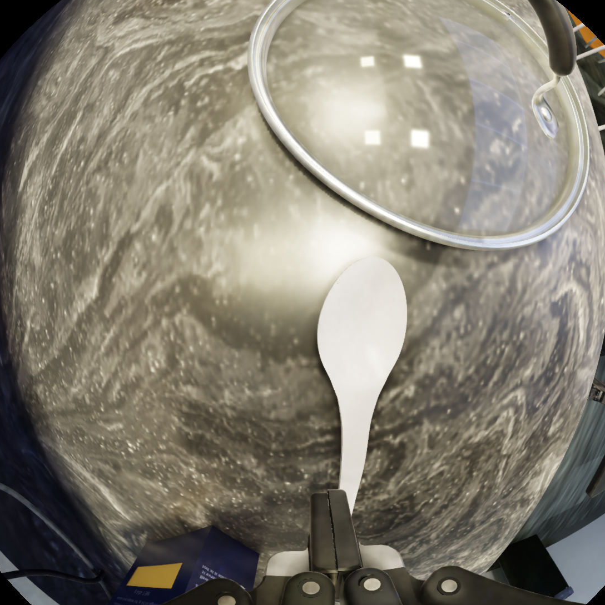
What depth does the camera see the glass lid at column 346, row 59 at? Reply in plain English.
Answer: About 6.7 centimeters from the camera.
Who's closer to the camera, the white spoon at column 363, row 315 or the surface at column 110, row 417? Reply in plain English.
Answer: It's the white spoon at column 363, row 315.
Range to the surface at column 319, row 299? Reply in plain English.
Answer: Estimated at 10.4 centimeters.
